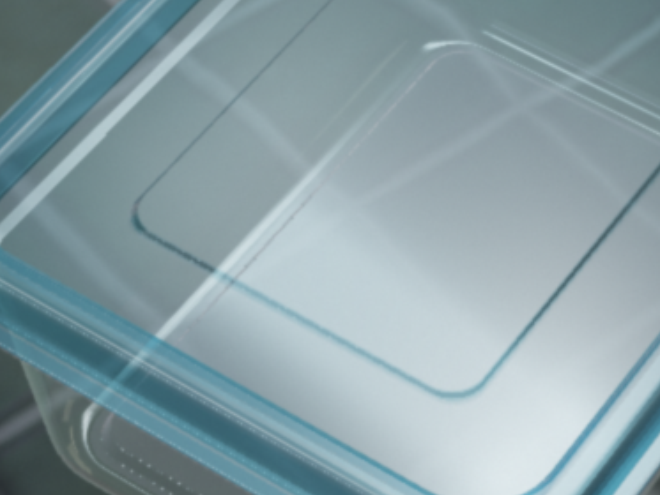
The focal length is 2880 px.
The spot at pixel (18, 476) sits 450 millimeters from the camera.
The distance separating the spot at pixel (11, 425) and the spot at pixel (18, 377) is roughly 9 millimeters.
The distance from the camera to the spot at pixel (20, 368) is 464 millimeters.
The distance between the lens and the spot at pixel (41, 434) is 456 millimeters.
The spot at pixel (4, 52) lies at a distance from the spot at pixel (7, 87) of about 9 millimeters.
The 3D distance between the spot at pixel (41, 434) and the spot at pixel (20, 368) comes to 14 millimeters.
